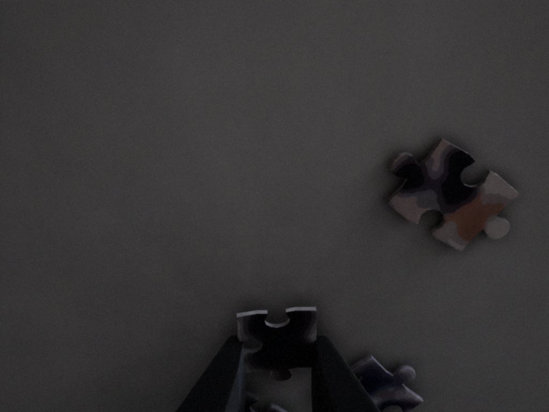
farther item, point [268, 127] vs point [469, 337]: Point [469, 337]
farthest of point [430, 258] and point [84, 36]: Point [430, 258]
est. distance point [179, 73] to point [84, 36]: 1.6 centimeters
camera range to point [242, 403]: 10.1 centimeters
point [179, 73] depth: 8.5 centimeters
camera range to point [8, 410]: 12.5 centimeters
